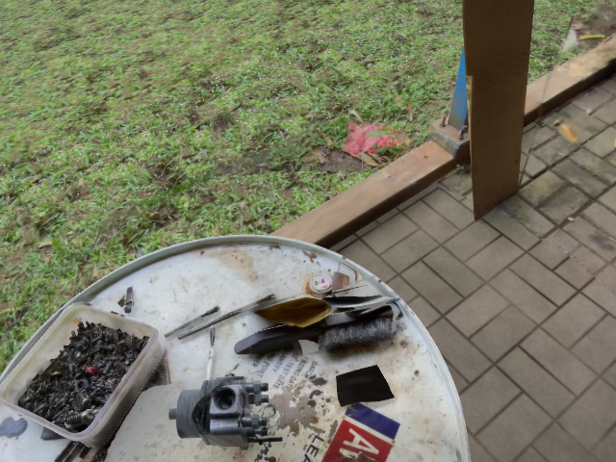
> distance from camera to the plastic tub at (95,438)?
~0.550 m
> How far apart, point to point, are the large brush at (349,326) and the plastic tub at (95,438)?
~0.329 m
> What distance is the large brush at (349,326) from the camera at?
~0.634 m
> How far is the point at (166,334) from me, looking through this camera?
~0.657 m
